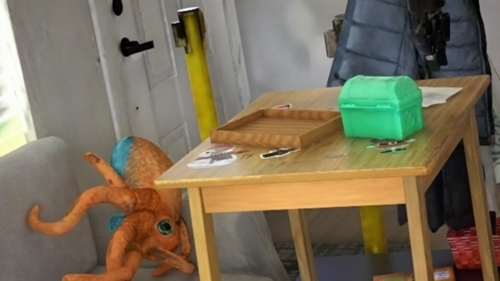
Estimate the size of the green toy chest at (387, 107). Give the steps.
Real size ≈ 15.4 cm
Edges: (337, 106), (421, 108)
Size in pixels = √((421 − 337)² + (108 − 106)²) = 84 px
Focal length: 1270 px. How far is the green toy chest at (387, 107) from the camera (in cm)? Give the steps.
Distance = focal length × real size / size in pixels = 1270 × 15.4 / 84 = 232.8 cm
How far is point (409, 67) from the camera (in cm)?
292.8
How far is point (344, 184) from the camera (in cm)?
222.4
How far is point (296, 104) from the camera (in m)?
2.669
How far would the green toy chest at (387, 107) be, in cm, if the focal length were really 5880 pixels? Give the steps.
Distance = focal length × real size / size in pixels = 5880 × 15.4 / 84 = 1078.0 cm
